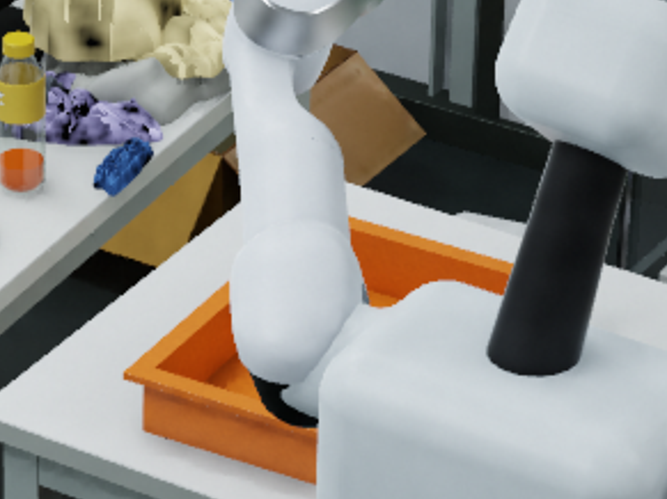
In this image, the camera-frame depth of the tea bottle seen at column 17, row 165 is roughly 16 feet.
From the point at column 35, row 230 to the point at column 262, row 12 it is 3 feet.
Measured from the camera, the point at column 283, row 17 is 13 feet away.
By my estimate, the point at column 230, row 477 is 15 feet from the camera.
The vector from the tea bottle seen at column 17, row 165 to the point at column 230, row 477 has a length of 2 feet.
